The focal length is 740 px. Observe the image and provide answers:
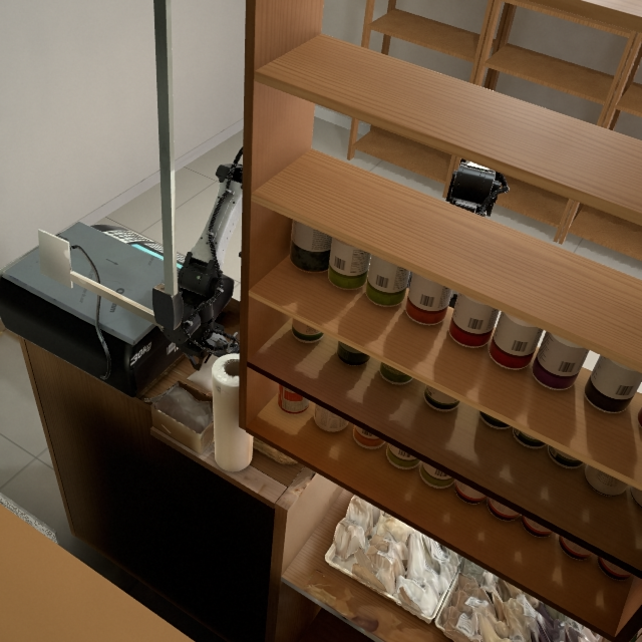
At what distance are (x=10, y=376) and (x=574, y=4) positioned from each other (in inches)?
110.56

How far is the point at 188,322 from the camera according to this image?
1.486 meters

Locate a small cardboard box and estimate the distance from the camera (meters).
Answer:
(175, 427), 1.612 meters

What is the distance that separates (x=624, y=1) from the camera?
70.5 cm

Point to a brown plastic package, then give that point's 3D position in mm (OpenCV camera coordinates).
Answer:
(464, 625), at (314, 665, 1619)

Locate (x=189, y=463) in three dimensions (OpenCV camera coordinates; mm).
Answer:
(-316, 342, 1775)

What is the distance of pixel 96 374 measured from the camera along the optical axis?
171.1 cm

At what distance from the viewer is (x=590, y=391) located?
1074 mm

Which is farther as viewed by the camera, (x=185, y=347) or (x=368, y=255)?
(x=185, y=347)

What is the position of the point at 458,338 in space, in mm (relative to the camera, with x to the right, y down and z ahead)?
(213, 27, 1142)

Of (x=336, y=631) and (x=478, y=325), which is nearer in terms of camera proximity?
(x=478, y=325)

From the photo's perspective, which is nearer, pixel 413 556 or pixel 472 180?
pixel 472 180

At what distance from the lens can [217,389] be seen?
1.429 metres

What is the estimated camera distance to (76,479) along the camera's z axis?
7.308 feet

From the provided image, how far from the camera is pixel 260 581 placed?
1930 mm

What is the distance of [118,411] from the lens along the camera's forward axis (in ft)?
5.975

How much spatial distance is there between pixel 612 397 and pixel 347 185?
19.30 inches

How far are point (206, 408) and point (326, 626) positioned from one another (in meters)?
1.050

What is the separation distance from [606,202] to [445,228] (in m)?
0.288
